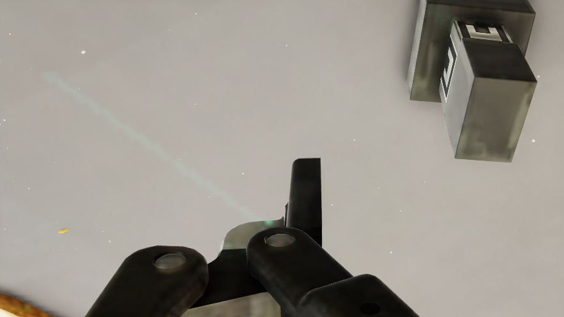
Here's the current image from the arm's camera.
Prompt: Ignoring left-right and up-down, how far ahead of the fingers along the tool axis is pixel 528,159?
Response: 13.1cm.

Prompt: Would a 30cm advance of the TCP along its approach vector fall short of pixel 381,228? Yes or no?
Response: no

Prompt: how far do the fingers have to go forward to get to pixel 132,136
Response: Pixel 132,136 is 13.1cm ahead.

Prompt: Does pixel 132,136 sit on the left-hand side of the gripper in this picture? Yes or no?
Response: yes

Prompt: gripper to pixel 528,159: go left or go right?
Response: Right!

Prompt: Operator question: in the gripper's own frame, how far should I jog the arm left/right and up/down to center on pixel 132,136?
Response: The gripper should go 11.3cm left and 3.9cm down.

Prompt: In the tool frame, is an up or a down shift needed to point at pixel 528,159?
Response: Move the gripper down.

